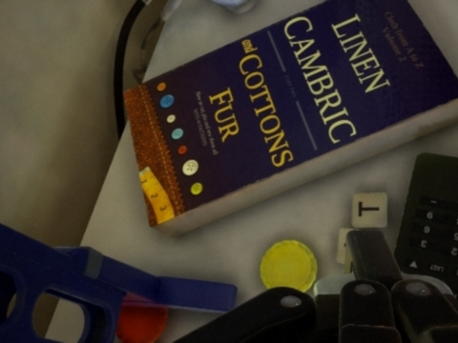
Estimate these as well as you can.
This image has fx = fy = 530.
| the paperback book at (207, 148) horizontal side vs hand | left |
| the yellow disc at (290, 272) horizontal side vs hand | left |
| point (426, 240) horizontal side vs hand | right |
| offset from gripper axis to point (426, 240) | 4.4 cm right, then 2.9 cm down |
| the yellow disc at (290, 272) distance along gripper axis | 10.6 cm |
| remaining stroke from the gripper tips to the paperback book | 14.5 cm |
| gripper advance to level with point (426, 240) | 8.1 cm |
